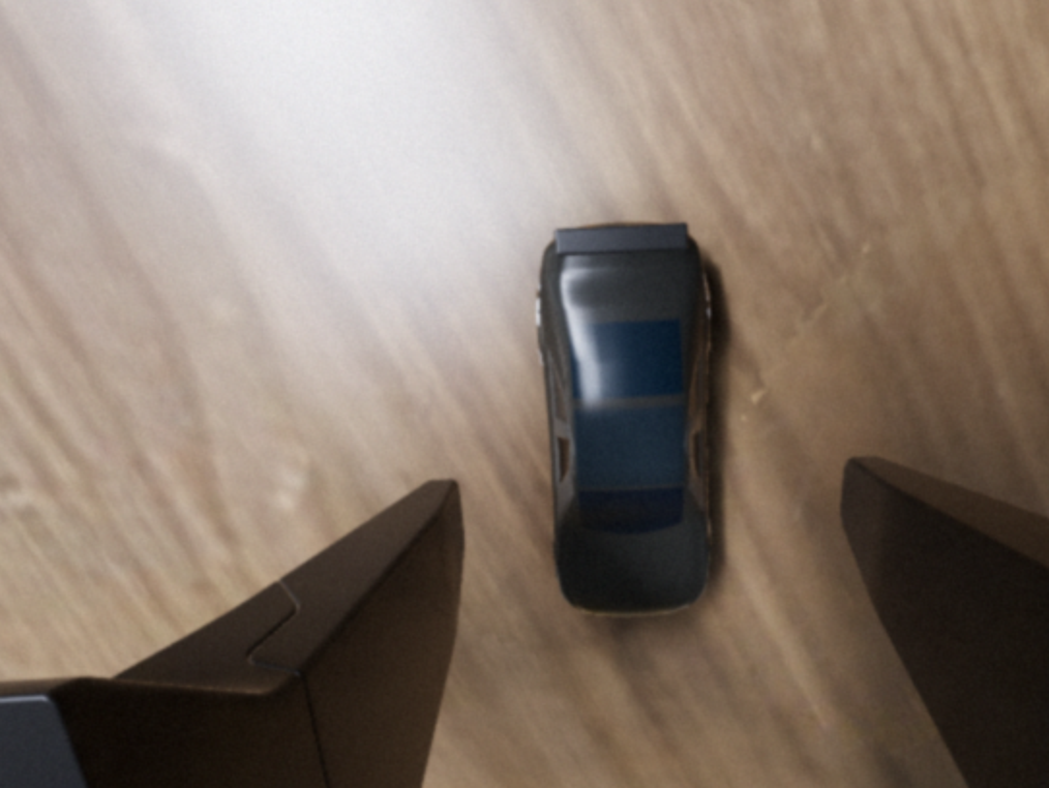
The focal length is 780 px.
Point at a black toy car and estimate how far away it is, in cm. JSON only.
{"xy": [633, 492], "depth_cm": 13.1}
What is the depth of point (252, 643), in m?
0.063
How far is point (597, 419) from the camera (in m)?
0.126
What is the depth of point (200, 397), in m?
0.148
